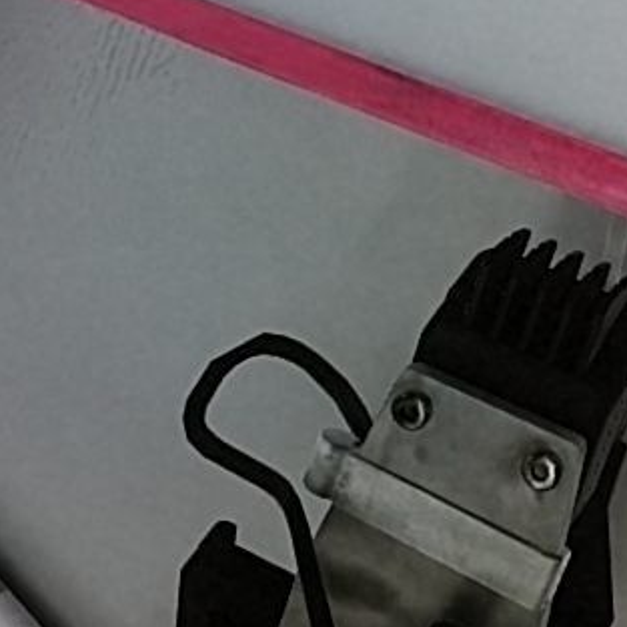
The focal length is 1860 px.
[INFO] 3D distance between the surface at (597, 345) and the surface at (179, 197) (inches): 8.6
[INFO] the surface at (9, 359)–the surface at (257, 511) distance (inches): 3.5
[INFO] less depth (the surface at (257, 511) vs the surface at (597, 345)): surface at (597, 345)
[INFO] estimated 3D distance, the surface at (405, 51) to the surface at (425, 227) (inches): 11.0
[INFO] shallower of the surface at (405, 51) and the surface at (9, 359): surface at (405, 51)
